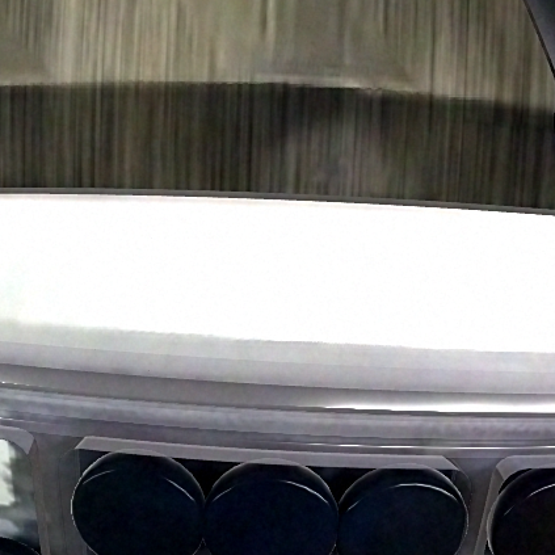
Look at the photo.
Distance of the spot at pixel <205, 236> from the lens?
A) 85 millimeters B) 149 millimeters
Answer: B)
Estimate depth: the spot at pixel <261, 68>.
A) 912 millimeters B) 2002 millimeters C) 1351 millimeters D) 2966 millimeters
Answer: A)
camera distance: the spot at pixel <91, 472> less than the spot at pixel <72, 117>?
A) No B) Yes
Answer: B)
What's the depth of the spot at pixel <120, 8> in this frame?
A) 891 millimeters B) 433 millimeters
Answer: A)
How far away does the spot at pixel <470, 24> sit from the point where this was shot?
A) 1958 millimeters B) 2894 millimeters C) 1324 millimeters D) 895 millimeters
Answer: D)
Can you tell how far the spot at pixel <337, 173> is from the camera?
A) 281 millimeters B) 516 millimeters C) 945 millimeters
Answer: C)
The spot at pixel <261, 68> is how far from the spot at pixel <91, 472>?
A) 851 millimeters B) 1862 millimeters C) 389 millimeters D) 178 millimeters
Answer: A)
